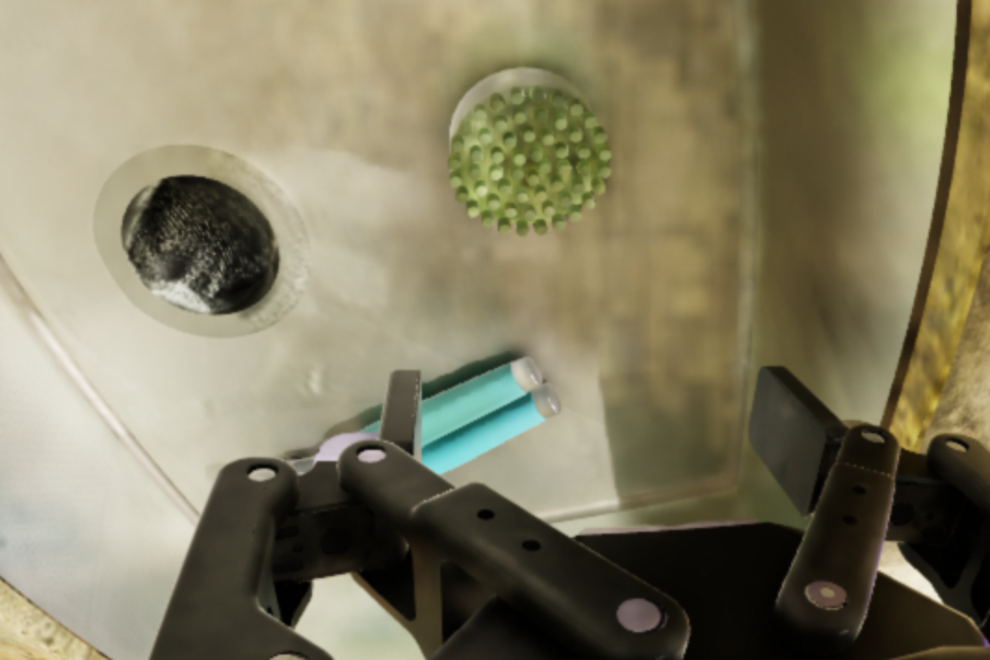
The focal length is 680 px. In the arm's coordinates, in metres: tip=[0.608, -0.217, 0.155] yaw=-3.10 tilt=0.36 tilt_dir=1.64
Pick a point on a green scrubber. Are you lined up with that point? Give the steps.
Green scrubber: pixel (534, 168)
Going straight down, the gripper lands at: (539, 174)
Error right in the image ≈ -0.002 m
Error up in the image ≈ 0.003 m
Image right, in the arm's axes = (cos(yaw), sin(yaw)) = (cos(-3.10), sin(-3.10)) = (-0.999, -0.042)
Image up, in the arm's axes = (-sin(yaw), cos(yaw)) = (0.042, -0.999)
Move = error right × image right + error up × image up = -0.002 × (-0.999, -0.042) + 0.003 × (0.042, -0.999) = (0.002, -0.003) m
New position = tip + move = (0.608, -0.217) + (0.002, -0.003) = (0.610, -0.220) m
Length of the move = √(0.002² + (-0.003)²) = 0.004 m
Lined up (within 0.02 m)? 0.004 < 0.02, so yes
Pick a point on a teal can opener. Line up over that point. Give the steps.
Teal can opener: pixel (485, 419)
Going straight down, the gripper lands at: (539, 174)
Error right in the image ≈ -0.017 m
Error up in the image ≈ -0.158 m
Image right, in the arm's axes = (cos(yaw), sin(yaw)) = (cos(-3.10), sin(-3.10)) = (-0.999, -0.042)
Image up, in the arm's axes = (-sin(yaw), cos(yaw)) = (0.042, -0.999)
Move = error right × image right + error up × image up = -0.017 × (-0.999, -0.042) + (-0.158) × (0.042, -0.999) = (0.010, 0.159) m
New position = tip + move = (0.608, -0.217) + (0.010, 0.159) = (0.618, -0.058) m
Length of the move = √(0.010² + 0.159²) = 0.159 m
Lined up already (within 0.02 m)? 0.159 ≥ 0.02, so no
